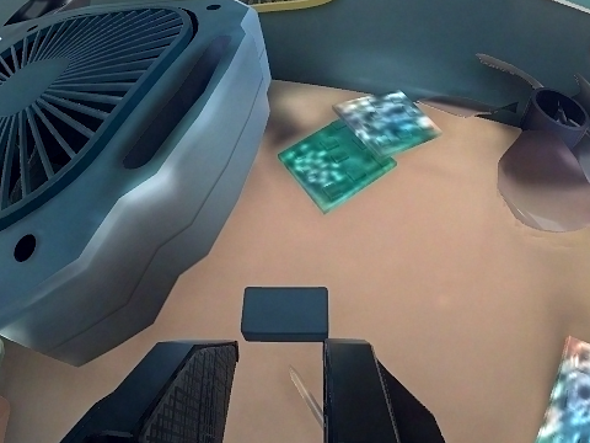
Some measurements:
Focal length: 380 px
(1) In this image, is the point at (130, 5) over 20 inches away from the camera? Format: JSON
Solution: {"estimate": false}
(2) Could you work out the distance between the small dark blue block at (268, 321) and the blue grey fan at (143, 161), in inches? Format: JSON
Solution: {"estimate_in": 2.7}
(3) Seen from the camera, which is farther off, the small dark blue block at (268, 321) or the blue grey fan at (143, 161)? Format: JSON
Solution: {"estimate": "blue grey fan"}
(4) What is the distance between the camera and the dark propeller at (575, 138), in inches? Format: JSON
Solution: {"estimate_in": 6.1}
(5) How far away does the circuit board at (381, 131) sit from the point where this was shot, in inches? Format: JSON
Solution: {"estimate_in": 6.8}
